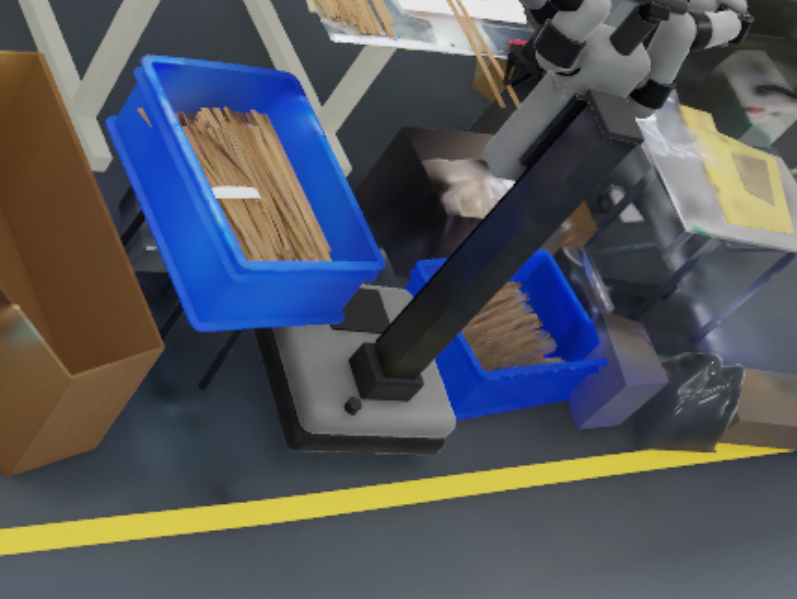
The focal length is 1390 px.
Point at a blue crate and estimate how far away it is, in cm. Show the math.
Pixel: (199, 230)
Edges: (188, 59), (301, 326)
Apparent size = sqrt((301 - 188)^2 + (326 - 59)^2) = 290 px
Physical size: about 65.3 cm
Depth = focal length * physical size / apparent size = 1390 * 65.3 / 290 = 313.0 cm
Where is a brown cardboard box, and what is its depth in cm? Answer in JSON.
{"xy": [4, 280], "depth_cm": 341.9}
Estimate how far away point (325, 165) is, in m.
3.245
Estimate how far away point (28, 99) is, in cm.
335.3
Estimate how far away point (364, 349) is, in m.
3.580
